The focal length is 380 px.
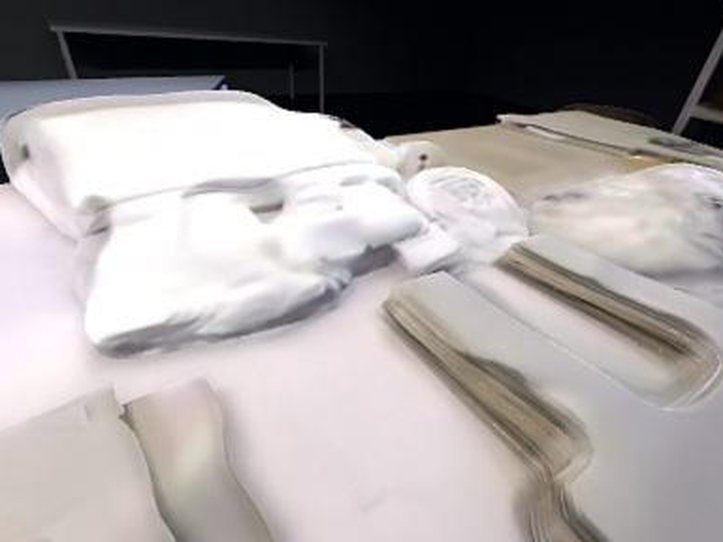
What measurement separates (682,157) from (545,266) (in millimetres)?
903

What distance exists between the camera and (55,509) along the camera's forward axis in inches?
9.60

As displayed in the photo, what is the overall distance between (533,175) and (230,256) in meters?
0.715

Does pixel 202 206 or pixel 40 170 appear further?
pixel 40 170

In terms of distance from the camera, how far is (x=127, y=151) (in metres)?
0.620

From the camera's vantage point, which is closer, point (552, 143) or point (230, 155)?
point (230, 155)

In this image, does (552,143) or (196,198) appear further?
(552,143)

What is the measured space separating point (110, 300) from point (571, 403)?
0.437 metres

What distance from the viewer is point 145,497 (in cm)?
24.2

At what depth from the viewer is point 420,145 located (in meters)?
0.824

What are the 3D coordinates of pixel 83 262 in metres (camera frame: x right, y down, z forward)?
(-0.302, -0.010, 0.440)

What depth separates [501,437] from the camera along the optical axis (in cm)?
31.8

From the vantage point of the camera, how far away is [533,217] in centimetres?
65.6

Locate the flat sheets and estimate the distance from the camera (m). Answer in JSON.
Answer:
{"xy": [584, 136], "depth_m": 1.154}

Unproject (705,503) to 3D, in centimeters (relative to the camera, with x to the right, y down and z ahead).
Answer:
(23.3, 15.7, 24.1)

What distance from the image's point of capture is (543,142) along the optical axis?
3.738 feet

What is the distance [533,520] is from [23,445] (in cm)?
35.6

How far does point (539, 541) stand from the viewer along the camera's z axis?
0.814 feet
